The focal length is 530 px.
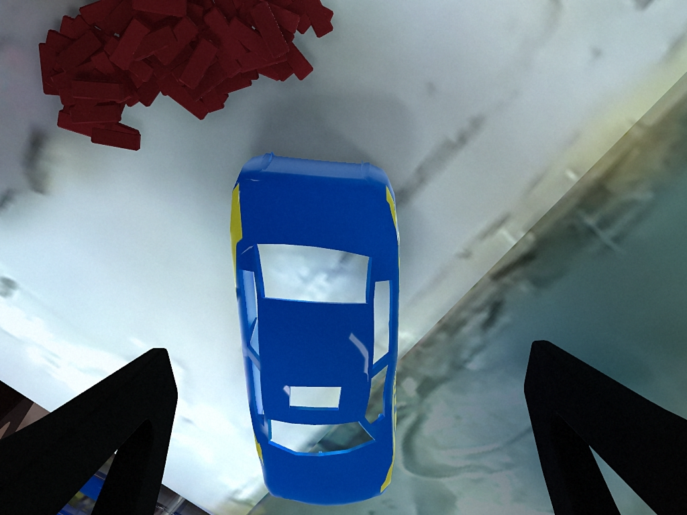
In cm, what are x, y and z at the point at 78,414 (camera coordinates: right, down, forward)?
(-4.0, 2.3, 8.0)

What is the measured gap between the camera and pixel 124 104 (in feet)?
0.514

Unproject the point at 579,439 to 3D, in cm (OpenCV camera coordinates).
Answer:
(4.4, 3.4, 9.9)

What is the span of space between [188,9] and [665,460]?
14.7 centimetres

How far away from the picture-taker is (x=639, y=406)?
7.7 cm

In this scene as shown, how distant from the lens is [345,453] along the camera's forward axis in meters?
0.178

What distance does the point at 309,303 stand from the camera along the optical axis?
0.149 metres

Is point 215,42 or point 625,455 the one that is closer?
point 625,455

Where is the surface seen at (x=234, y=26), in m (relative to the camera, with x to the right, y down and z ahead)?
(-0.030, -0.064, 0.147)

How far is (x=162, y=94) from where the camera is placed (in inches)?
6.11

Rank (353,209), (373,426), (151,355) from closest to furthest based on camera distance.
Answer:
(151,355) → (353,209) → (373,426)

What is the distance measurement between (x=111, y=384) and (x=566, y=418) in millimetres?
79

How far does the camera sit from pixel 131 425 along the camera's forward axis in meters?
0.093

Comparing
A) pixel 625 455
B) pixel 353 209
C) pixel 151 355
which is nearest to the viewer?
pixel 625 455

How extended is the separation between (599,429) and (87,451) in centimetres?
7.7

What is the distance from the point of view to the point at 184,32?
0.475 feet

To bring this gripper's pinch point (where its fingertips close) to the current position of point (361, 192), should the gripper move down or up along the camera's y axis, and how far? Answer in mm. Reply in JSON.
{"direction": "up", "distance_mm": 41}

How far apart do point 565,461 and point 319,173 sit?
0.304ft

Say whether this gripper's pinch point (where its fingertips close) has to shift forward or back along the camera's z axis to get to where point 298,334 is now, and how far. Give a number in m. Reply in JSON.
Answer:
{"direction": "forward", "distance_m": 0.036}

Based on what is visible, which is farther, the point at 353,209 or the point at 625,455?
the point at 353,209

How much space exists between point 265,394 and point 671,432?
0.366 ft

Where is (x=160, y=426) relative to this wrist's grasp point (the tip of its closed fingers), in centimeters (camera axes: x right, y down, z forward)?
(-3.8, 1.0, -0.8)

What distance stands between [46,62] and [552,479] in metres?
0.165

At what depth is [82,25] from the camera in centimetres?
14.8

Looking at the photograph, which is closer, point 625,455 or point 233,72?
point 625,455

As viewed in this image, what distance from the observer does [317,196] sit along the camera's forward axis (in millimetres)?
146

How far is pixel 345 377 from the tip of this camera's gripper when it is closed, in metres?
0.042
